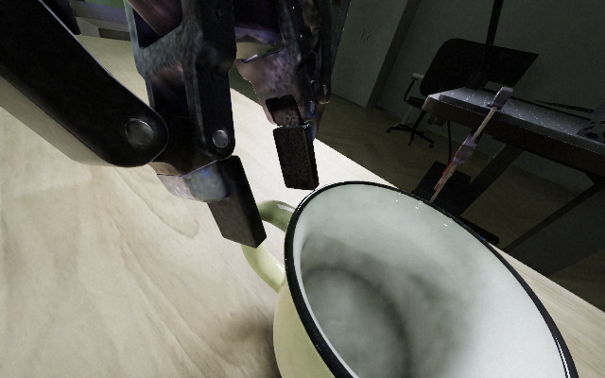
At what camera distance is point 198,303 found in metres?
0.123

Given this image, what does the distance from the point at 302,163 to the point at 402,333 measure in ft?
0.401

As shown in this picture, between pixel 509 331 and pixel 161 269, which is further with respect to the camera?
pixel 161 269

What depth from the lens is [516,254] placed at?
17.49 inches

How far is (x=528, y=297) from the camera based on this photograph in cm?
7.3

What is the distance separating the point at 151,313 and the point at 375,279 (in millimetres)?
143

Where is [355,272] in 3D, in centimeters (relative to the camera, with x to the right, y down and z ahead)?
(4.0, 6.3, 14.9)

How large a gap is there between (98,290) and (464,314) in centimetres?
19.7

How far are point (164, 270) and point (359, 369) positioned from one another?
13.4 centimetres

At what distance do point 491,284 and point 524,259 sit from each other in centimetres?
55.6

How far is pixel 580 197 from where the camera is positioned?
364 millimetres

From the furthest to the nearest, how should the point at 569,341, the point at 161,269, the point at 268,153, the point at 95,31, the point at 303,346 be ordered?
the point at 95,31 > the point at 268,153 > the point at 569,341 > the point at 161,269 > the point at 303,346

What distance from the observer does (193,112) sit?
0.170 feet

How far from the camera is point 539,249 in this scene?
416 mm

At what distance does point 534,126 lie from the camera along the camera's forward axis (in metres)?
0.318

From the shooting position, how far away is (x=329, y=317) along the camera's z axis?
122 millimetres

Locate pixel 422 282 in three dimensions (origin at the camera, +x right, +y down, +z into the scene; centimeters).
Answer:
(6.9, 5.4, 11.5)

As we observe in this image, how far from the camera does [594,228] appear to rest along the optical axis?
35.7cm

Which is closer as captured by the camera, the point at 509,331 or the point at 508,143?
the point at 509,331

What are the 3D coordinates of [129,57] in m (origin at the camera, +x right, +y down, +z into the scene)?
(-0.450, -0.344, 0.516)

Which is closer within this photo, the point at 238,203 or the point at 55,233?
the point at 238,203

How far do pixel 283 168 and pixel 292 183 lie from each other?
0.035 ft

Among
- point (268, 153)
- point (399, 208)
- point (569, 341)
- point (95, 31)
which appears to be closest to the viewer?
point (399, 208)
